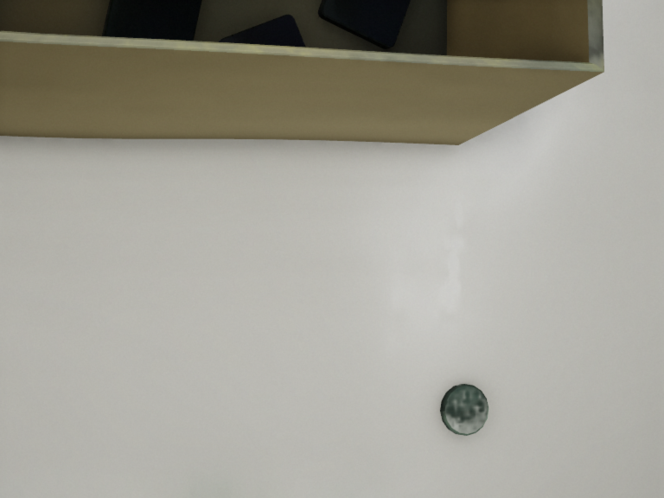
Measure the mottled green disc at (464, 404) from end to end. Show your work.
Physical size ≈ 1.4 cm
Endpoints: (464, 383), (464, 435)
Size in pixels = 435 − 383 = 52 px
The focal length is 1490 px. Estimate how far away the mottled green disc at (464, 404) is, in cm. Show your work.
Distance = focal length × physical size ÷ size in pixels = 1490 × 1.4 ÷ 52 = 40.1 cm
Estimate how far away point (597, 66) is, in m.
0.35
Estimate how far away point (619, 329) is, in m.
0.43
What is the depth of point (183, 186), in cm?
38.6
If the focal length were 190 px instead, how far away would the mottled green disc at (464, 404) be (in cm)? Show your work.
Distance = focal length × physical size ÷ size in pixels = 190 × 1.4 ÷ 52 = 5.1 cm
